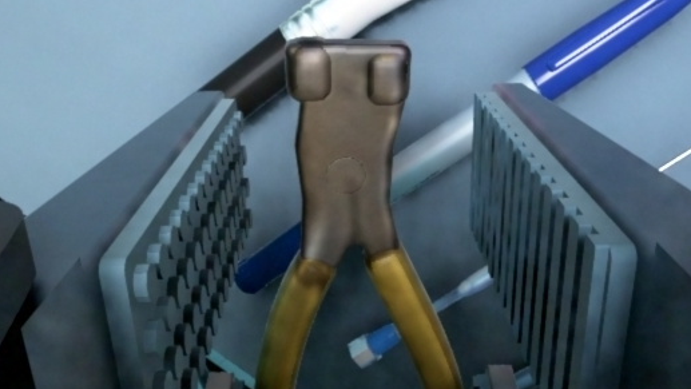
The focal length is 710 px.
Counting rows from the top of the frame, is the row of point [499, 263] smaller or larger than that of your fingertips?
Larger
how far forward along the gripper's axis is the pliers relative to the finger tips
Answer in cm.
0.7 cm
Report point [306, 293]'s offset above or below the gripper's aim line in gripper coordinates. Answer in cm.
Down by 2.6 cm
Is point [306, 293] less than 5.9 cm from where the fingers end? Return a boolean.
True
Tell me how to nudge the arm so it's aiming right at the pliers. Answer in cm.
Left by 0.2 cm, then up by 0.8 cm
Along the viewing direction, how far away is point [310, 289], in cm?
12.8 cm
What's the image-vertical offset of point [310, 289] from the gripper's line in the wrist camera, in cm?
Down by 2.5 cm
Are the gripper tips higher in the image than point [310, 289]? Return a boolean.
True
